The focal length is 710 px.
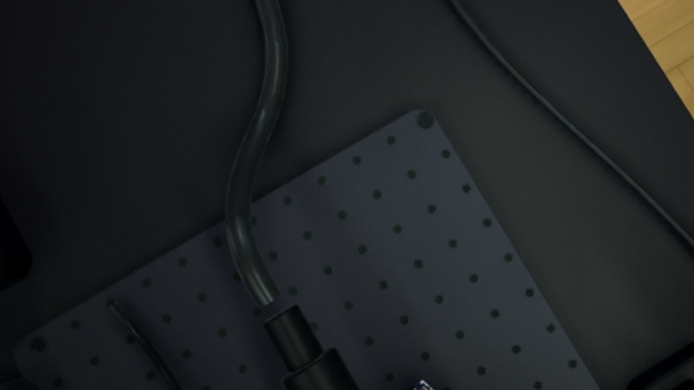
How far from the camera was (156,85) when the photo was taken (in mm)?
472

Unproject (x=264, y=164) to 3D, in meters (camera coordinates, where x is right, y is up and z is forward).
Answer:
(-0.054, 0.020, 0.467)

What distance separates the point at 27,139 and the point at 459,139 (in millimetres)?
282

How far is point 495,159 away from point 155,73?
23.1 centimetres

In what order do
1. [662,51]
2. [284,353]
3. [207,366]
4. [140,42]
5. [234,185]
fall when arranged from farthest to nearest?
[662,51] → [140,42] → [207,366] → [234,185] → [284,353]

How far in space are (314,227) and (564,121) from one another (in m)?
0.176

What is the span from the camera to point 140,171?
46.8 cm

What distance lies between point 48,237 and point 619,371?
0.377 m

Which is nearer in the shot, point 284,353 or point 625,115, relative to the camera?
point 284,353

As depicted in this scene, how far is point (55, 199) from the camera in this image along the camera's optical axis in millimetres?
468

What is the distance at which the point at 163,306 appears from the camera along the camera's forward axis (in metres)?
0.449

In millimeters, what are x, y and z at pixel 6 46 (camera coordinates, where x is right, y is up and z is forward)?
(-226, 99, 476)

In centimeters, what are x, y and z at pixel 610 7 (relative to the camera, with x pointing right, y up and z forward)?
(17.6, 12.6, 47.0)

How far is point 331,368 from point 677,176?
0.865ft

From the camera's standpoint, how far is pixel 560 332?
1.452 feet

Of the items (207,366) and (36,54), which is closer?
(207,366)

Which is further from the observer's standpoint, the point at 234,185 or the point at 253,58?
the point at 253,58

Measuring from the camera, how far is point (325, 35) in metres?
0.473

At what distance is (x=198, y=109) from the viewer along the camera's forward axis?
47.1 centimetres

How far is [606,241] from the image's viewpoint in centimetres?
45.9

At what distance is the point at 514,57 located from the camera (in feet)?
1.539

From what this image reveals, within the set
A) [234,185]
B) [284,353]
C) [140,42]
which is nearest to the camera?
[284,353]

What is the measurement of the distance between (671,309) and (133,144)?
36.5 centimetres
